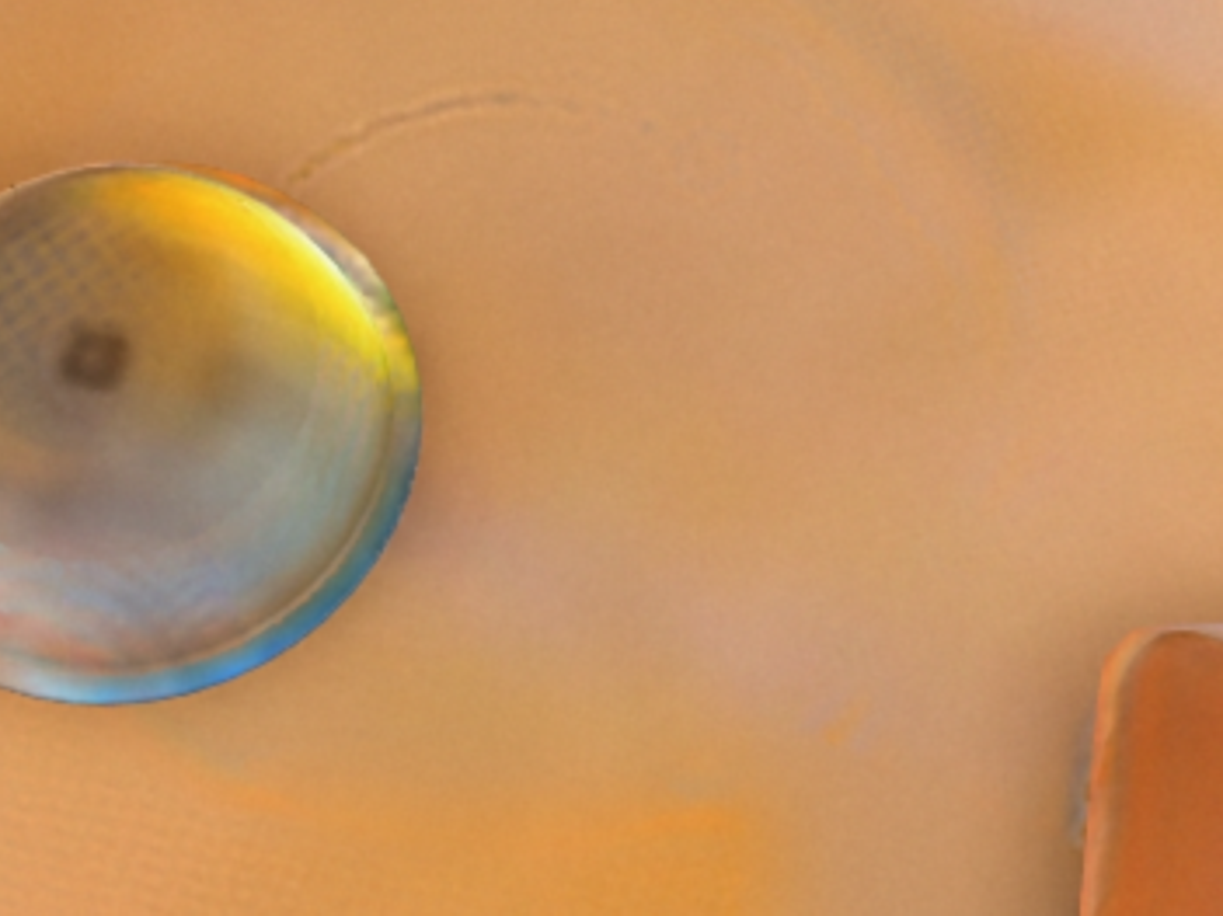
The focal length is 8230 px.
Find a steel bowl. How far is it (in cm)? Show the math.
Pixel: (67, 534)
Endpoints: (123, 161), (123, 703)
Size in the image = 703 - 161 = 542 px
Actual size ≈ 5.1 cm
Depth = focal length * actual size / size in the image = 8230 * 5.1 / 542 = 77.4 cm
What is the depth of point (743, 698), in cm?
76.4
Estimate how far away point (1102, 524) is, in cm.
76.8
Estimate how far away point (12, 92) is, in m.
0.804
